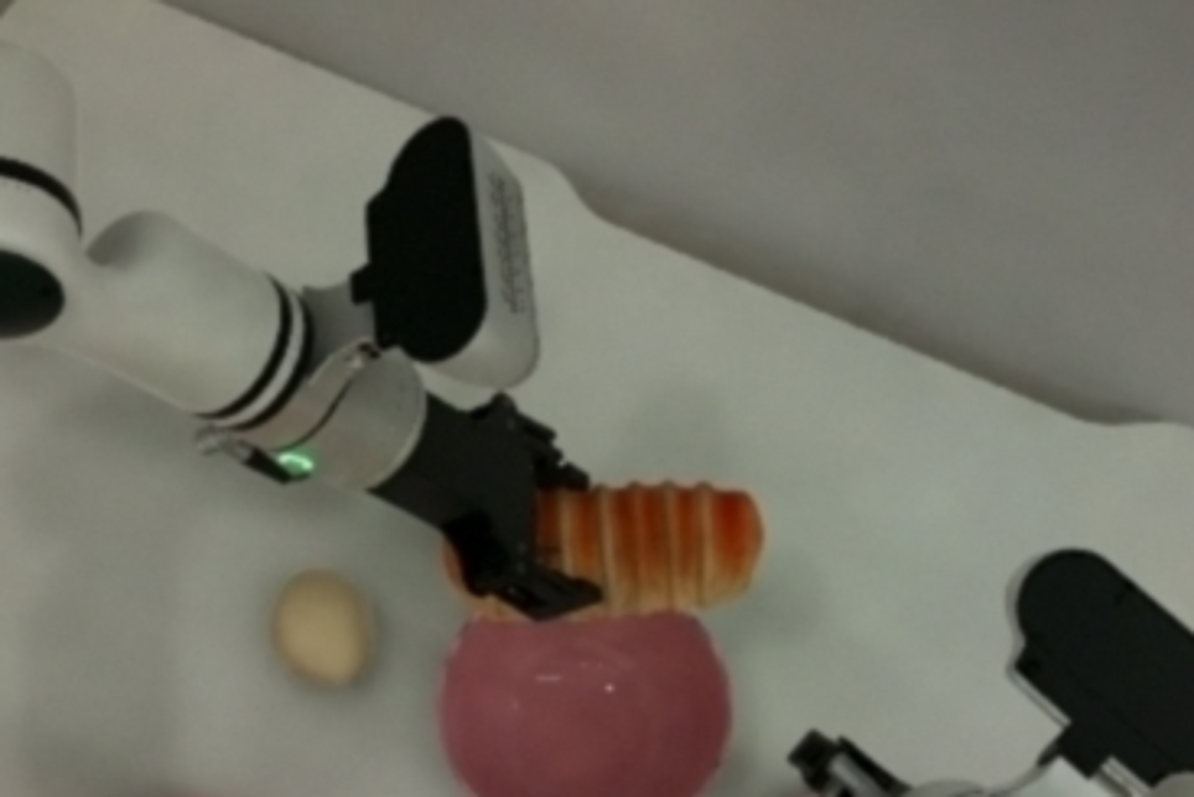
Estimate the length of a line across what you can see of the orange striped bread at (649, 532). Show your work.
Physical size ≈ 5.9 cm
Edge pixels: (645, 484), (656, 611)
Size in pixels = √((656 − 645)² + (611 − 484)²) = 127 px
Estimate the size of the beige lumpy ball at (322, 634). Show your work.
Physical size ≈ 6.2 cm
Edge pixels: (322, 569), (322, 683)
Size in pixels = 683 − 569 = 114 px
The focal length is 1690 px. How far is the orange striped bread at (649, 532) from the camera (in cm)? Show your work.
Depth = focal length × physical size / size in pixels = 1690 × 5.9 / 127 = 78.5 cm
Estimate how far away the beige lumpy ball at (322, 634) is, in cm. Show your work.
Depth = focal length × physical size / size in pixels = 1690 × 6.2 / 114 = 91.9 cm
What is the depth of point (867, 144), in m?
0.91
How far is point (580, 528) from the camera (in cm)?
76.5
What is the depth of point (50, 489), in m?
1.01
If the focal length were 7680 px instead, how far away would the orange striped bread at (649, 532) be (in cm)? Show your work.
Depth = focal length × physical size / size in pixels = 7680 × 5.9 / 127 = 356.8 cm
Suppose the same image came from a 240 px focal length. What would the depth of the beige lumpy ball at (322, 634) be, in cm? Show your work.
Depth = focal length × physical size / size in pixels = 240 × 6.2 / 114 = 13.1 cm
